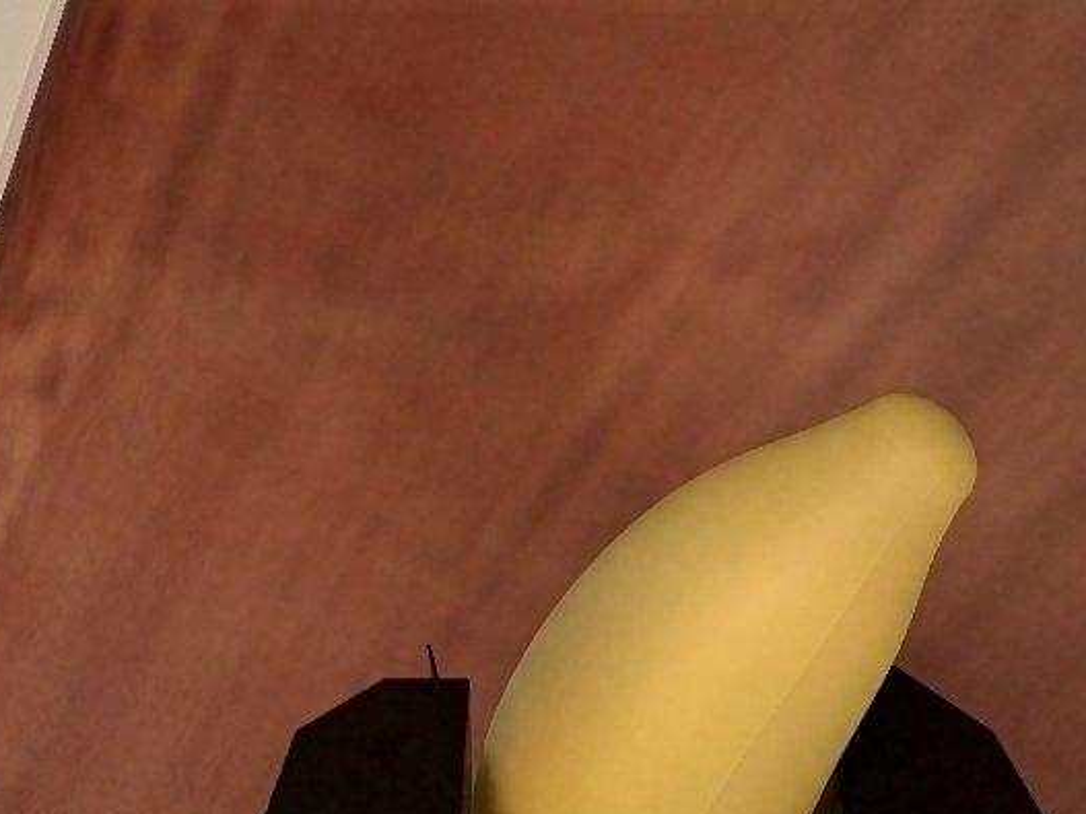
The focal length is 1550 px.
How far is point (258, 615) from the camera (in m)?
0.169
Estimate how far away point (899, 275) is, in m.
0.144
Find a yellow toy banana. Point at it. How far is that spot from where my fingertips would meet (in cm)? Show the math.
Where the fingertips would meet: pixel (633, 764), depth ≈ 12.1 cm
Yellow toy banana: pixel (716, 771), depth ≈ 9.4 cm
Ahead = object depth - fingertip depth = 9.4 - 12.1 = -2.7 cm
Right of the fingertips ≈ 0.3 cm
Down from the fingertips ≈ -0.4 cm
Distance = √(ahead² + right² + down²) = √((-2.7)² + 0.3² + (-0.4)²) = 2.7 cm
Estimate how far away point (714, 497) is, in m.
0.092
